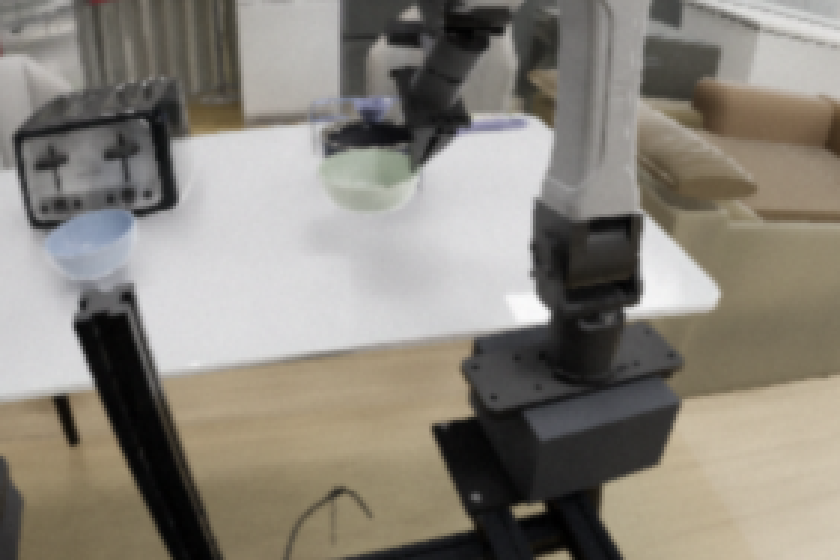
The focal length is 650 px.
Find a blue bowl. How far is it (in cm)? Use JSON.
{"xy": [87, 233], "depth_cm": 79.6}
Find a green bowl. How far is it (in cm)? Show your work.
Location: (358, 174)
Edge pixels: (318, 181), (419, 181)
Size in pixels = 419 - 318 = 101 px
Physical size ≈ 12.1 cm
Depth = focal length × physical size / size in pixels = 650 × 12.1 / 101 = 77.9 cm
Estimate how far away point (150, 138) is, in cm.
81.8
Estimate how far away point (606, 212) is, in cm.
46.7
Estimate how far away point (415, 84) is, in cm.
70.8
